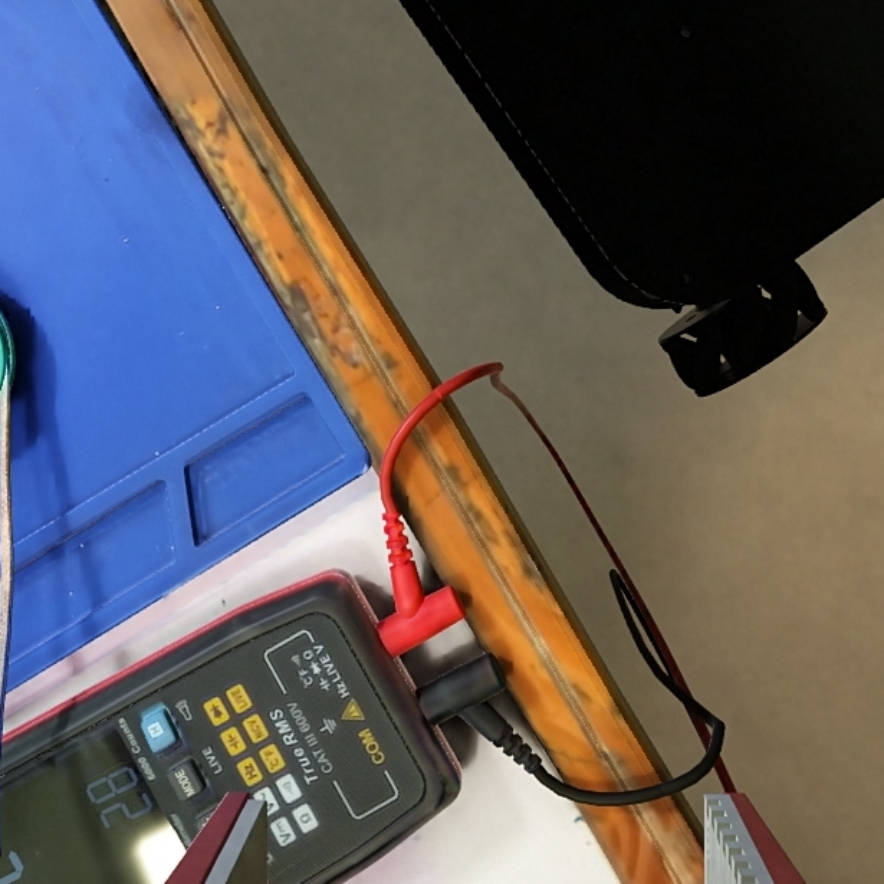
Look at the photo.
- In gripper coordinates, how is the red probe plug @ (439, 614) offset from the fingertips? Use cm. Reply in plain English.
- 1.2cm to the left, 1.5cm up and 9.1cm forward in the gripper frame.
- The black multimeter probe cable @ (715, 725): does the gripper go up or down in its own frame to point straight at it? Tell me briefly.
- You'd move down.
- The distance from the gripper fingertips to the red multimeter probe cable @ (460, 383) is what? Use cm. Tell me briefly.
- I estimate 12.2cm.
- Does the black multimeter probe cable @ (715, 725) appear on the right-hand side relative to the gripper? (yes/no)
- yes
